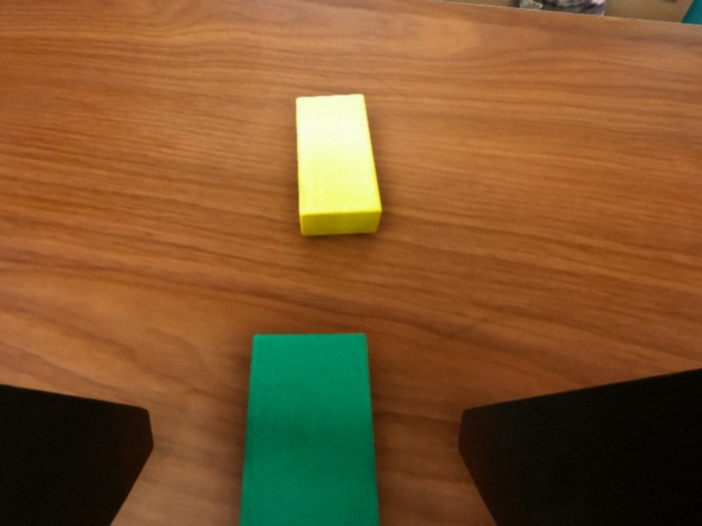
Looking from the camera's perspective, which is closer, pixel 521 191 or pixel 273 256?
pixel 273 256

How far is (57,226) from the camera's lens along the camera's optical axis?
133mm

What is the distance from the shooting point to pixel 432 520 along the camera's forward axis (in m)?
0.102

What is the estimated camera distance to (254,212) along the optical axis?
0.466 ft

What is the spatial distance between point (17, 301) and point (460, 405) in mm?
156

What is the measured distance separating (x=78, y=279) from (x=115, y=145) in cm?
6.6

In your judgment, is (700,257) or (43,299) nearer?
(43,299)

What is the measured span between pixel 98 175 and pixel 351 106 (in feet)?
0.366

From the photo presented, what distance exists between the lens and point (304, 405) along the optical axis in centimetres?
8.4

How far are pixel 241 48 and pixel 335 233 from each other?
126 millimetres

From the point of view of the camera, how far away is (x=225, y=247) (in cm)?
13.4

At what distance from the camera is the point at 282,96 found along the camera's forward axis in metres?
0.173

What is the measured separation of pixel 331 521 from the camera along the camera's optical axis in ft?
0.244

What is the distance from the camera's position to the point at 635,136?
173mm

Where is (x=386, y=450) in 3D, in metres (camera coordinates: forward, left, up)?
(0.108, -0.009, -0.055)

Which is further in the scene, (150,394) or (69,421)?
(150,394)

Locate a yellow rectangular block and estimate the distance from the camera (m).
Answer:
[335, 175], 0.133 m

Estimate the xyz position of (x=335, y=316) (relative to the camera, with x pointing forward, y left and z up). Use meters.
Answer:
(0.125, 0.006, -0.018)
